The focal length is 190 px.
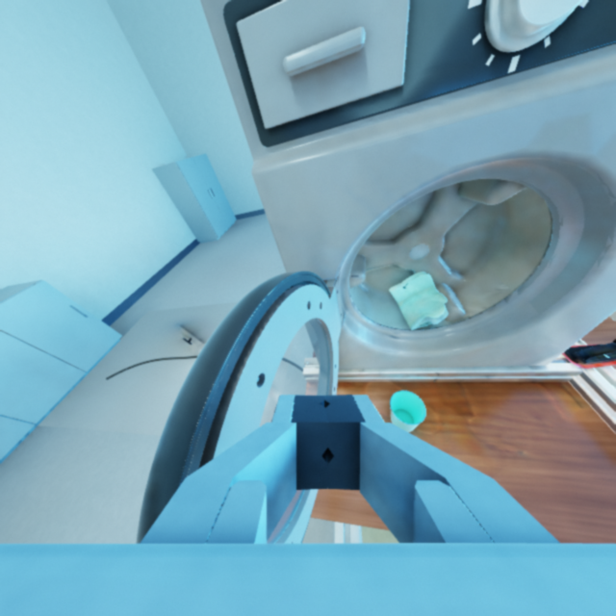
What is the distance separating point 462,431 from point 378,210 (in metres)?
0.366

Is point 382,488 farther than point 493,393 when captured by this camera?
No

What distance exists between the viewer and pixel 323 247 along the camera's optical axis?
0.206 m

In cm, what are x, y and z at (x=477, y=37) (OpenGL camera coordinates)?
(10.3, 16.4, -11.6)

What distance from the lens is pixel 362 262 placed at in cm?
31.3

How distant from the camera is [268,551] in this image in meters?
0.017

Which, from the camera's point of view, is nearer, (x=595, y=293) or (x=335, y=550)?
(x=335, y=550)

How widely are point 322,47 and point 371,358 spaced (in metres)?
0.354

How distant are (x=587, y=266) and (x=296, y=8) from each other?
1.115ft

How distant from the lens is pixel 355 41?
11.1 cm

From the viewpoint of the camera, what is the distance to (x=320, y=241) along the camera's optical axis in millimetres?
201

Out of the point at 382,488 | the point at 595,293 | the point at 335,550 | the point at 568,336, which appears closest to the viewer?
the point at 335,550

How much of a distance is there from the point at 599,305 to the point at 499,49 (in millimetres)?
289

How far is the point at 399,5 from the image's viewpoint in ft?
0.358

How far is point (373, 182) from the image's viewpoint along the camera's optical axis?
0.160 m

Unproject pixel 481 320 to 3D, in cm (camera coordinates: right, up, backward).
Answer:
(26.9, -2.0, -29.6)

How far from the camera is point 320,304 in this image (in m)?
0.189
